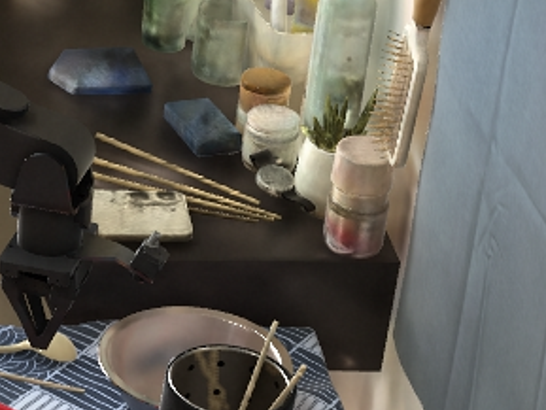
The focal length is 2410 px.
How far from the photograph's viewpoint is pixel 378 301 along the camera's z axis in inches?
93.29

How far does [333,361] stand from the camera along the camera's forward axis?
7.861ft

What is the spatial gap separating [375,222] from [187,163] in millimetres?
239

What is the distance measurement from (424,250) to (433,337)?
0.276 feet

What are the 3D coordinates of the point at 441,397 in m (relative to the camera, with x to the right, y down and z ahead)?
(0.154, 0.176, 2.210)

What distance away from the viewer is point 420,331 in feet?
7.449

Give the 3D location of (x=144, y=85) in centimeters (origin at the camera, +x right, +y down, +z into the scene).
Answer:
(-13.8, -12.8, 258.5)

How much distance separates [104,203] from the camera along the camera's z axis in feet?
7.710

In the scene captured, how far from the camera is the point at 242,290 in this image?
2.332 meters

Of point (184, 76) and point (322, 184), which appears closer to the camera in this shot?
point (322, 184)

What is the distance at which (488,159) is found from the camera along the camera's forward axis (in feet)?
6.791

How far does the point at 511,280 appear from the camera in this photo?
2.023 meters

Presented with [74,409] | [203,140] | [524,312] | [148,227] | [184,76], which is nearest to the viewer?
[524,312]

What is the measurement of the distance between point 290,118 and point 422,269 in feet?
0.916

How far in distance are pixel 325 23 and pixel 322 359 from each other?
1.118ft

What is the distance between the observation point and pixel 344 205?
2326mm

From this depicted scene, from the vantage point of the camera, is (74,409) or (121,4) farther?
(121,4)
